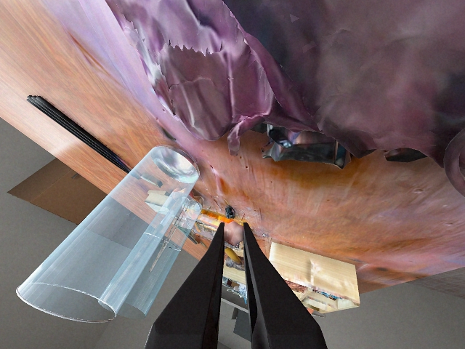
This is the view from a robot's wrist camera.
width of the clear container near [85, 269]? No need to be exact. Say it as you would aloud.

six centimetres

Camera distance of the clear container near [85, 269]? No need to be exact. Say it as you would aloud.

eleven centimetres

